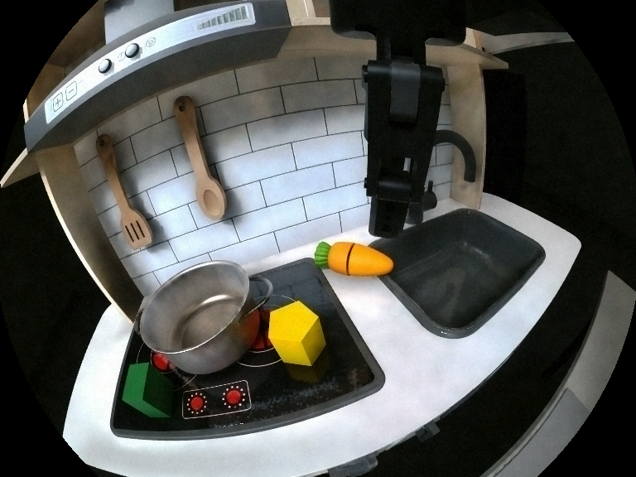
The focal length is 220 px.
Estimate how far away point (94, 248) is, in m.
0.186
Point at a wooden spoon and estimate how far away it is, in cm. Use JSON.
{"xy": [185, 118], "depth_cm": 18.6}
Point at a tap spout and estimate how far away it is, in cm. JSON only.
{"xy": [458, 140], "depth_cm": 26.1}
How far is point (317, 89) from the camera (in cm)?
23.6
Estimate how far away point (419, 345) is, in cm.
16.0
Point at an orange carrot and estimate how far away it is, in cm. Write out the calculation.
Position in the image: (378, 263)
Edge pixels: (348, 258), (393, 264)
Size in pixels = sqrt((393 - 348)^2 + (264 - 258)^2) = 45 px
Real size: about 4.7 cm
Distance = focal length * real size / size in pixels = 220 * 4.7 / 45 = 23.0 cm
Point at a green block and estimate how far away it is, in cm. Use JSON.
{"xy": [151, 383], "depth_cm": 11.9}
